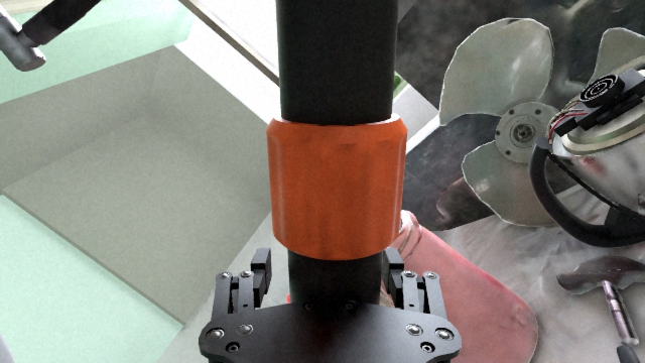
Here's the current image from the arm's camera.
To face the silver kettle located at (592, 150) head-on, the arm should shift in its camera frame up.
To be aimed dead at the point at (630, 99), I should move in my camera view up.
Relative to the jaws and in their own frame, the point at (622, 281) is 37.3 cm right, 14.2 cm down and 19.6 cm forward.
The gap between the jaw tips and the point at (544, 199) is about 40.8 cm.
With the gripper as reference, the point at (630, 99) sits to the right.
